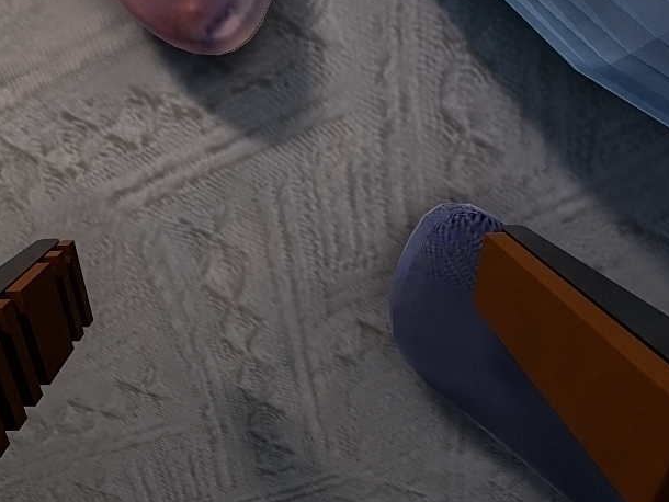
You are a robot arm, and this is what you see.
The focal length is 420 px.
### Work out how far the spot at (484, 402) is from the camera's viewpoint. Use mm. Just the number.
107

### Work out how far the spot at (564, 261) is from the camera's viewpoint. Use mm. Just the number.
64

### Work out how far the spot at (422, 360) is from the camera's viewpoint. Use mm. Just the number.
99

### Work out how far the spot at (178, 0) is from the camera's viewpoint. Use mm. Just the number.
68

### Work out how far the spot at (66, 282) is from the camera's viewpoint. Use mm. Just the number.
61

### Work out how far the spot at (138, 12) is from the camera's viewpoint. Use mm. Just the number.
69

